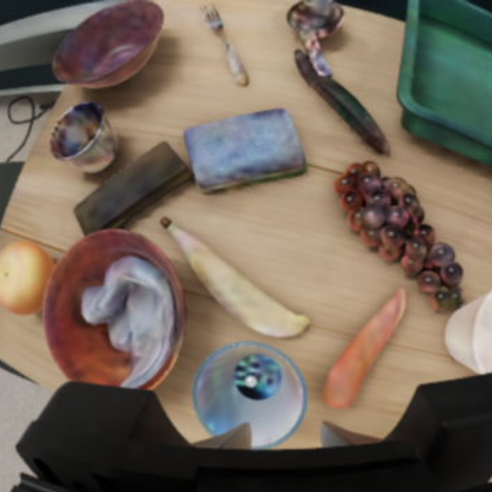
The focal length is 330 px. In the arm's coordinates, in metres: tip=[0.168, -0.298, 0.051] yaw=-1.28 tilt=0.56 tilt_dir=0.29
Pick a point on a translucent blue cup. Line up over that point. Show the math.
Translucent blue cup: pixel (257, 391)
Spot straight below the gripper: (284, 379)
Offset right in the image ≈ -0.025 m
Offset up in the image ≈ -0.013 m
Image right, in the arm's axes = (cos(yaw), sin(yaw)) = (cos(-1.28), sin(-1.28)) = (0.287, -0.958)
Image up, in the arm's axes = (-sin(yaw), cos(yaw)) = (0.958, 0.287)
Move = offset right · image right + offset up · image up = -0.025 · (0.287, -0.958) + (-0.013) · (0.958, 0.287) = (-0.020, 0.020) m
Goal = tip + move = (0.168, -0.298) + (-0.020, 0.020) = (0.148, -0.278) m
Length of the move = √((-0.020)² + 0.020²) = 0.028 m
Lined up to begin with (within 0.02 m)? 0.028 ≥ 0.02, so no
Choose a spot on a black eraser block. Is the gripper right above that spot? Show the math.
Black eraser block: pixel (165, 169)
Spot straight below the gripper: (284, 379)
Offset right in the image ≈ -0.115 m
Offset up in the image ≈ 0.201 m
Image right, in the arm's axes = (cos(yaw), sin(yaw)) = (cos(-1.28), sin(-1.28)) = (0.287, -0.958)
Image up, in the arm's axes = (-sin(yaw), cos(yaw)) = (0.958, 0.287)
Move = offset right · image right + offset up · image up = -0.115 · (0.287, -0.958) + 0.201 · (0.958, 0.287) = (0.160, 0.168) m
Goal = tip + move = (0.168, -0.298) + (0.160, 0.168) = (0.328, -0.130) m
Length of the move = √(0.160² + 0.168²) = 0.232 m
Lined up (within 0.02 m)? 0.232 ≥ 0.02, so no
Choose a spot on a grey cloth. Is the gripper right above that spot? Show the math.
Grey cloth: pixel (154, 317)
Spot straight below the gripper: (284, 379)
Offset right in the image ≈ -0.116 m
Offset up in the image ≈ 0.057 m
Image right, in the arm's axes = (cos(yaw), sin(yaw)) = (cos(-1.28), sin(-1.28)) = (0.287, -0.958)
Image up, in the arm's axes = (-sin(yaw), cos(yaw)) = (0.958, 0.287)
Move = offset right · image right + offset up · image up = -0.116 · (0.287, -0.958) + 0.057 · (0.958, 0.287) = (0.021, 0.127) m
Goal = tip + move = (0.168, -0.298) + (0.021, 0.127) = (0.189, -0.171) m
Length of the move = √(0.021² + 0.127²) = 0.129 m
Lined up (within 0.02 m)? 0.129 ≥ 0.02, so no
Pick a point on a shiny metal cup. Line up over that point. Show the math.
Shiny metal cup: pixel (91, 130)
Spot straight below the gripper: (284, 379)
Offset right in the image ≈ -0.227 m
Offset up in the image ≈ 0.273 m
Image right, in the arm's axes = (cos(yaw), sin(yaw)) = (cos(-1.28), sin(-1.28)) = (0.287, -0.958)
Image up, in the arm's axes = (-sin(yaw), cos(yaw)) = (0.958, 0.287)
Move = offset right · image right + offset up · image up = -0.227 · (0.287, -0.958) + 0.273 · (0.958, 0.287) = (0.196, 0.296) m
Goal = tip + move = (0.168, -0.298) + (0.196, 0.296) = (0.364, -0.002) m
Length of the move = √(0.196² + 0.296²) = 0.355 m
Lined up to begin with (within 0.02 m)? 0.355 ≥ 0.02, so no
